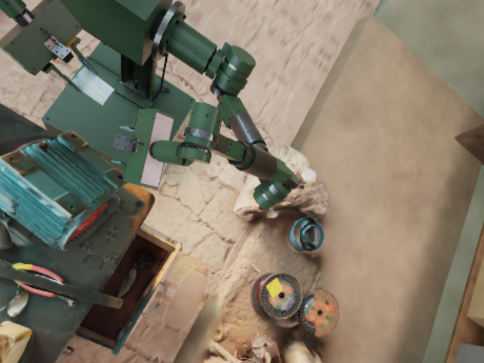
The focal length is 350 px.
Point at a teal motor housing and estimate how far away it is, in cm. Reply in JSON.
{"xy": [64, 180], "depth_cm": 75.7}
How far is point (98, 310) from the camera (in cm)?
111.2
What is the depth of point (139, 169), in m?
0.69
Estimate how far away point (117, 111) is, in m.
1.68
